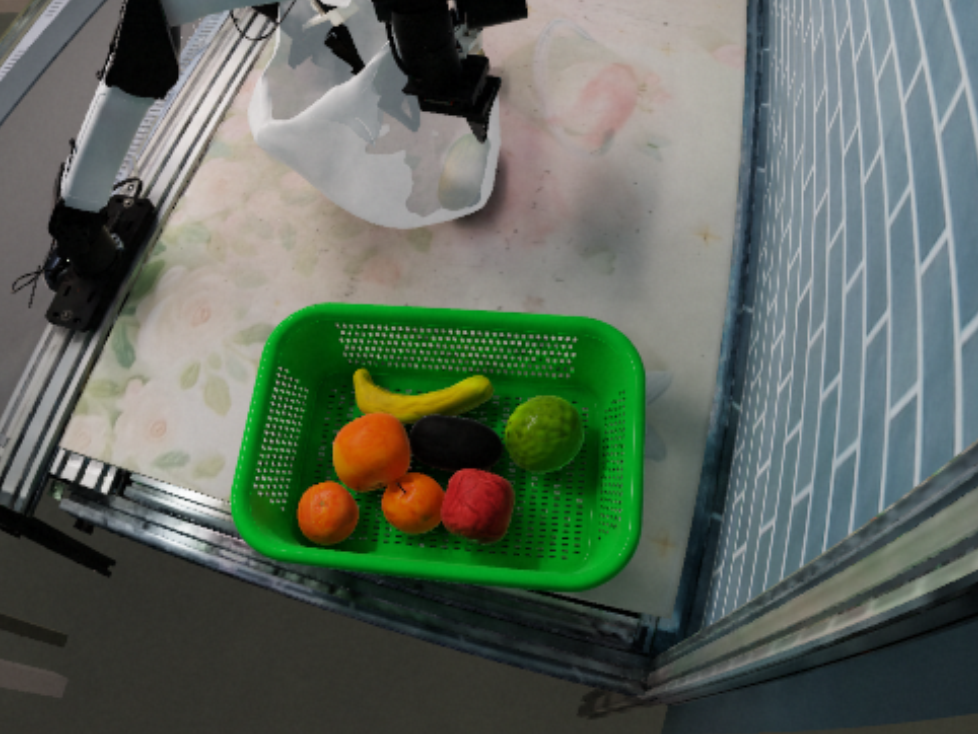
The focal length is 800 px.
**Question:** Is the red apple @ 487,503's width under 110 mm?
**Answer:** yes

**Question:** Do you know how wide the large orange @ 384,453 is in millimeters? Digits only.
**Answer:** 74

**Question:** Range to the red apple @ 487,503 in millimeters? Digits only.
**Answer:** 723

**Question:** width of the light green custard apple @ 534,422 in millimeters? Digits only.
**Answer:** 76

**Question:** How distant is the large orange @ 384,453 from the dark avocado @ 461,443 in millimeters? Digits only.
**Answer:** 75

